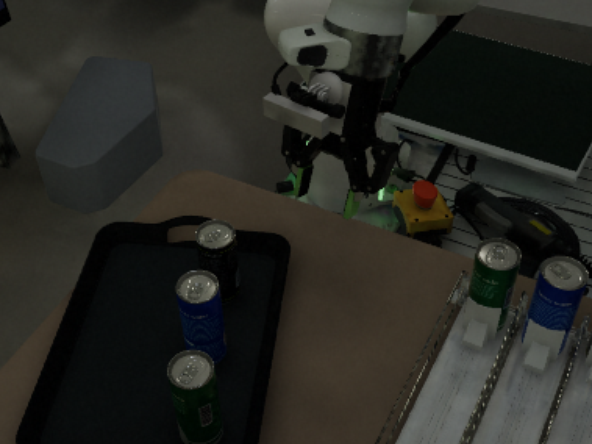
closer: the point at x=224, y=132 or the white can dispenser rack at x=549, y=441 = the white can dispenser rack at x=549, y=441
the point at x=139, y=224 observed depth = 1.22 meters
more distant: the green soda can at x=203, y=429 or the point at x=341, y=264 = the point at x=341, y=264
